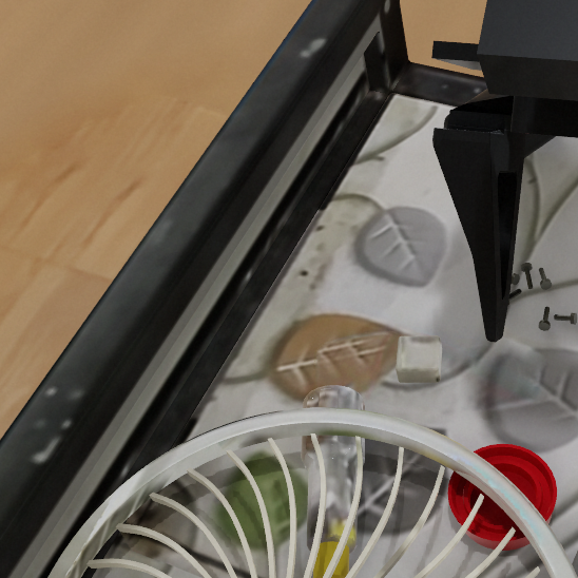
Of the two, the little white block at (x=427, y=350) and the spot at pixel (x=564, y=561), which one is farther back?
Answer: the little white block at (x=427, y=350)
Now find how far the spot at pixel (x=505, y=204) is from the little white block at (x=427, y=350). Answer in centimeters.
Answer: about 7.4 centimetres
How far is the spot at pixel (x=466, y=159) from me, looking through this camera? Answer in centimeters.
Answer: about 41.6 centimetres
Determine whether the spot at pixel (x=577, y=108) is located at a distance greater than 90 centimetres from the camera.
Answer: no
Is the spot at pixel (x=512, y=209) nearer than 70 centimetres to the camera or not?
Answer: yes
Check: the spot at pixel (x=421, y=429) nearer than 100 centimetres to camera?
Answer: yes
